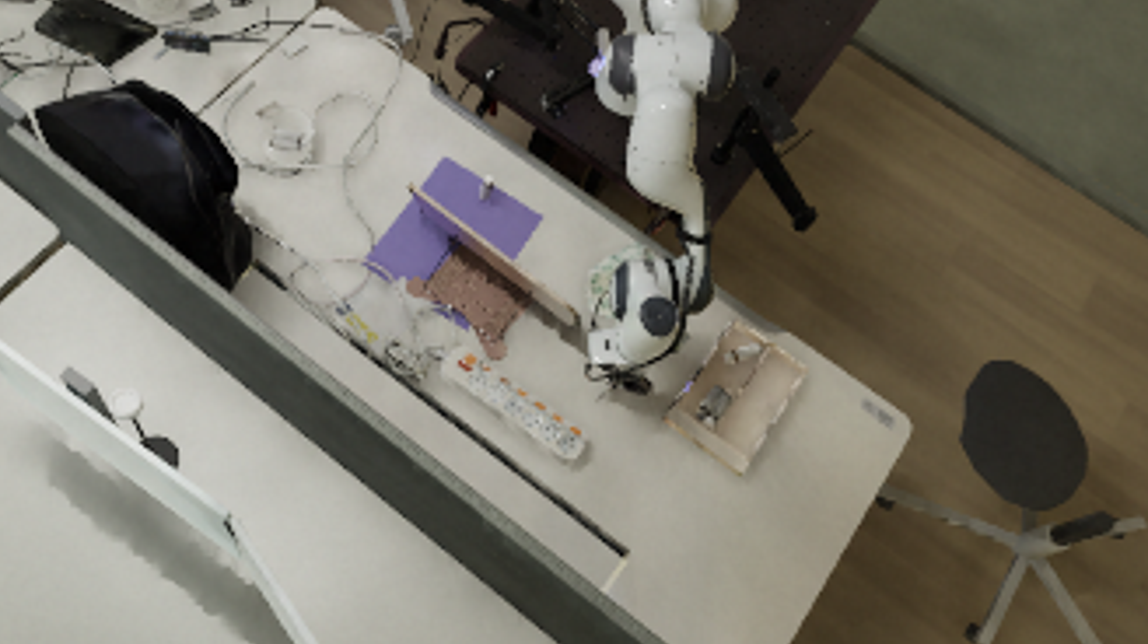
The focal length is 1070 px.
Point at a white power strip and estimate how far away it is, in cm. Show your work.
Position in the image: (495, 383)
Endpoints: (438, 351), (580, 452)
Size in the image = √((580 - 438)² + (452 - 351)²) = 174 px
Real size ≈ 33.9 cm
Depth = focal length · real size / size in the image = 1070 · 33.9 / 174 = 208.5 cm
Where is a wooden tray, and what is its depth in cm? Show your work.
Position in the image: (733, 432)
Endpoints: (697, 368), (775, 423)
Size in the image = √((775 - 697)² + (423 - 368)²) = 95 px
Real size ≈ 18.8 cm
Depth = focal length · real size / size in the image = 1070 · 18.8 / 95 = 211.7 cm
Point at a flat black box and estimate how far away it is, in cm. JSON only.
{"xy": [64, 26], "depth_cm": 238.5}
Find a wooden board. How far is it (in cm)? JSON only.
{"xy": [495, 281], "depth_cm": 224.5}
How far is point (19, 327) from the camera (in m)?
2.103
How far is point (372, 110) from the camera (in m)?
2.387
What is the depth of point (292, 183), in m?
2.305
